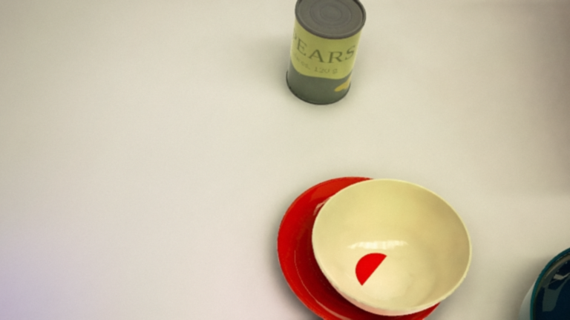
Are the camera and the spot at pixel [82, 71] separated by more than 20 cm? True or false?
True
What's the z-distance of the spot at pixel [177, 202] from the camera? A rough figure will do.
Approximately 44 cm
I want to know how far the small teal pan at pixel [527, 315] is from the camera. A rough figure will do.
Approximately 39 cm
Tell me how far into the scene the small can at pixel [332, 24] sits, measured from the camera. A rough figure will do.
Approximately 46 cm
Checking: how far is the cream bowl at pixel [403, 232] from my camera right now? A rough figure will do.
Approximately 43 cm
